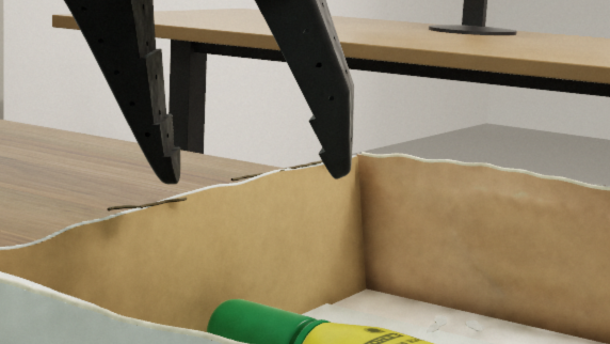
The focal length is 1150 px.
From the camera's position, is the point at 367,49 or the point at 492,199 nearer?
the point at 492,199

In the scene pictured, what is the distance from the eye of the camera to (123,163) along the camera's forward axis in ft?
2.52

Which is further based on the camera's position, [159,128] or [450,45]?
[450,45]

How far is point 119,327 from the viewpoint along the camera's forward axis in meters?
0.25

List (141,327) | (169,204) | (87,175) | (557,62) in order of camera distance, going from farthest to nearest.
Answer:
(557,62) > (87,175) > (169,204) > (141,327)

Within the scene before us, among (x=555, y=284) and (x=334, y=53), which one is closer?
(x=334, y=53)

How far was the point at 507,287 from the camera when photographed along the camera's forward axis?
0.45 metres

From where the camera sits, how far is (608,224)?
0.43m

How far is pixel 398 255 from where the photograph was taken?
476 millimetres

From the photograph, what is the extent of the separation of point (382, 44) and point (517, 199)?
1718 mm

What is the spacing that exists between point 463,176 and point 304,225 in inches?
2.72

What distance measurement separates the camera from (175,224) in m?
0.37

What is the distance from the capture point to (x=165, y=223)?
366 mm

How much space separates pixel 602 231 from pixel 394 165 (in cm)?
8.8

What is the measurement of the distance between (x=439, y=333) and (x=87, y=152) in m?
0.43

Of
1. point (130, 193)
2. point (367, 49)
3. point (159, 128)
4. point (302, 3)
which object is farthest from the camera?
point (367, 49)

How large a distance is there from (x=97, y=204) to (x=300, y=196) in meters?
0.24

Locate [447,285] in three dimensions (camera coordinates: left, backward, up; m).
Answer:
(-0.058, -0.466, -0.046)

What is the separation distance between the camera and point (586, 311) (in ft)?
1.43

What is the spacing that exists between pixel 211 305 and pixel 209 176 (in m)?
0.35

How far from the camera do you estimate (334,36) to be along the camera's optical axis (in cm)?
32.5

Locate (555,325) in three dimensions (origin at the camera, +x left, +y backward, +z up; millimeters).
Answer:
(-96, -443, -59)

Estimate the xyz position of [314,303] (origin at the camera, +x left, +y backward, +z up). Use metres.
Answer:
(-0.004, -0.452, -0.052)
